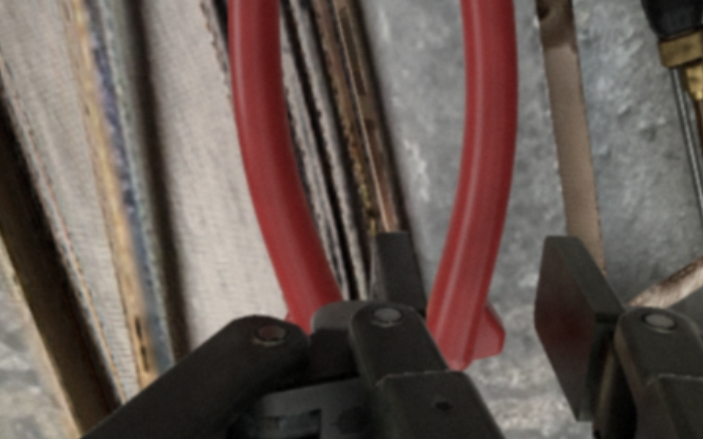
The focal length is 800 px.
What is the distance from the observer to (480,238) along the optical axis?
0.599 ft

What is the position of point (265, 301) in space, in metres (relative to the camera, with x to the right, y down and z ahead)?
(-0.022, 0.020, 0.198)

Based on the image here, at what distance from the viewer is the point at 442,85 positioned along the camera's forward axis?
0.611ft

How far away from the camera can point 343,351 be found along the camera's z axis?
0.125m

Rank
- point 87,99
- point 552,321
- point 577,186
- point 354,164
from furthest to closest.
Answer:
point 577,186, point 354,164, point 87,99, point 552,321

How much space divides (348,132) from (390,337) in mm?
93

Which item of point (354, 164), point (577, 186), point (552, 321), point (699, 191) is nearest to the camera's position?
point (552, 321)

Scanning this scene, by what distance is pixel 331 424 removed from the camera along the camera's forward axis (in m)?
0.121

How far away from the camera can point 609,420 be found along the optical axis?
0.428ft

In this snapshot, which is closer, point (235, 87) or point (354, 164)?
point (235, 87)

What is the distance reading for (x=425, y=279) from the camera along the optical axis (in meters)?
0.204

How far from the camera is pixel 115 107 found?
181mm

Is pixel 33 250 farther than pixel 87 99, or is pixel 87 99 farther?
pixel 33 250

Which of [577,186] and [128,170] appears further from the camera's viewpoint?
[577,186]

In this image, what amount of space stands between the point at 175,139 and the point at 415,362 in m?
0.095

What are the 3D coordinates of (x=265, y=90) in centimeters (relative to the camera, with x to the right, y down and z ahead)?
(-1.9, -2.8, 17.3)

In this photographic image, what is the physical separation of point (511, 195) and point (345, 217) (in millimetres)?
42

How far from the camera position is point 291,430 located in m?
0.118

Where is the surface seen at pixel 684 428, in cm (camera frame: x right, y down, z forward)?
(3.8, 2.4, 9.3)

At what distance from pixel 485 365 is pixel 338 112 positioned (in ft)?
0.254

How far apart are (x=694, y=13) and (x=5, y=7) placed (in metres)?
0.659

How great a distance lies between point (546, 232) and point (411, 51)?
2.22 inches

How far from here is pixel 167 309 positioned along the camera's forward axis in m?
0.199
